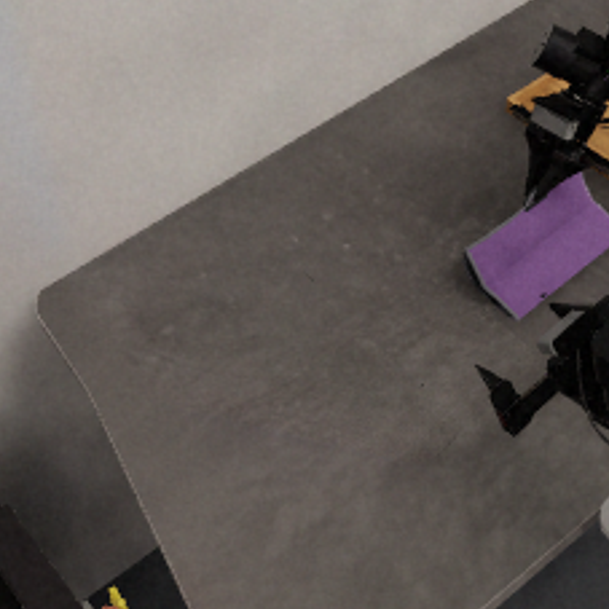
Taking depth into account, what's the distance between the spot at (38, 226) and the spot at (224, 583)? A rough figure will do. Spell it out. fifty-four centimetres
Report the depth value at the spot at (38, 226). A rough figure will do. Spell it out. one hundred sixty-three centimetres
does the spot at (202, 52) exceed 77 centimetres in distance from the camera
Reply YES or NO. YES
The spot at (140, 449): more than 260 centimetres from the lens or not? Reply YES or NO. NO
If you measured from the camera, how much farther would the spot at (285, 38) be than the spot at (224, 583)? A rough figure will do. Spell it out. thirty-two centimetres
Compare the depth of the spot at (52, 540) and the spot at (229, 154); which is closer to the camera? the spot at (229, 154)
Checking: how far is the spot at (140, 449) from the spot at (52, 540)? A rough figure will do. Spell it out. sixty-two centimetres
